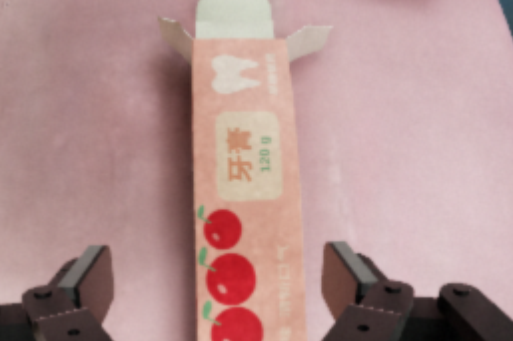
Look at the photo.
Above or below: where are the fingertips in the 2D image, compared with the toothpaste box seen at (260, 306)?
In the 2D image, the fingertips are above the toothpaste box seen at (260, 306).
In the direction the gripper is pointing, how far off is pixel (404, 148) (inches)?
About 3.1 in.
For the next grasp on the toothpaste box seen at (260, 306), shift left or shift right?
Looks like right.
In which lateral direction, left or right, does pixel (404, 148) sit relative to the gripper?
I'm going with right.
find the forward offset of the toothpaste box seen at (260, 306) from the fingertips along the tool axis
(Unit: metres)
I'd say 0.014 m.
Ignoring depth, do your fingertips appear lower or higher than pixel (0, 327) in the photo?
In the photo, the fingertips appear higher than pixel (0, 327).
